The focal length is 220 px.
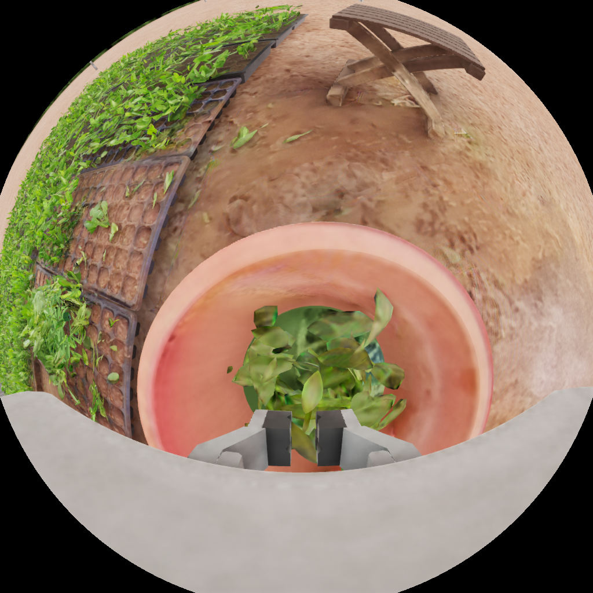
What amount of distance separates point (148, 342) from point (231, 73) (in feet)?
1.960

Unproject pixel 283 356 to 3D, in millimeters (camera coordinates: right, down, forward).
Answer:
(-11, 50, 176)

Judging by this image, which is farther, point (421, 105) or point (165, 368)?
point (421, 105)

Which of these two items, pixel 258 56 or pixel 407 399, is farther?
pixel 258 56

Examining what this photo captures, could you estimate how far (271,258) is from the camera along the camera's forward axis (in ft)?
0.325

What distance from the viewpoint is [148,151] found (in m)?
0.289

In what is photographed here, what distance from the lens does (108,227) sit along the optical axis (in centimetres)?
29.0

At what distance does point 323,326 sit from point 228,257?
0.101m

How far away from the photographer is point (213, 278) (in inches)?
3.85

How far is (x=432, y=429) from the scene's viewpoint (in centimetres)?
11.8

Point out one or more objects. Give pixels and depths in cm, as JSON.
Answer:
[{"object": "small green leaf", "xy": [310, 391], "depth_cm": 7.5}, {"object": "wooden stool", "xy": [431, 104], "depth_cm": 25.0}, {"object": "seedling tray", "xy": [154, 117], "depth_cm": 25.9}]

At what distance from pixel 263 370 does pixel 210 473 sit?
151 millimetres

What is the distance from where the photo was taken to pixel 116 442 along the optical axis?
2.8 centimetres

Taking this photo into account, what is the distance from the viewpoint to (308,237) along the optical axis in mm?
97

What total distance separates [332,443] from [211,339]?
105 mm

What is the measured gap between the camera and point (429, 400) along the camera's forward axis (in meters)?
0.134

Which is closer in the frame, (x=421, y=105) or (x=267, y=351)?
(x=267, y=351)

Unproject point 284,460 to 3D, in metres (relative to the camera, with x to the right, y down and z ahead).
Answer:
(-0.004, 0.059, 0.061)
